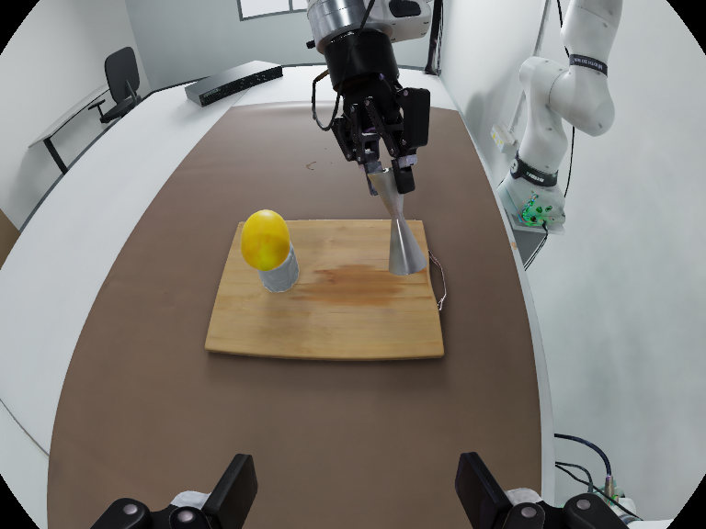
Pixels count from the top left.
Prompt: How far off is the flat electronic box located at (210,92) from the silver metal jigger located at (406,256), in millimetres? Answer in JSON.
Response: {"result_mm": 1051}

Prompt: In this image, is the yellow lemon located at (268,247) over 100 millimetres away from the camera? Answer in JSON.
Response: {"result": true}

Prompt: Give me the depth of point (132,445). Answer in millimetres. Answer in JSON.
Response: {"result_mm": 261}

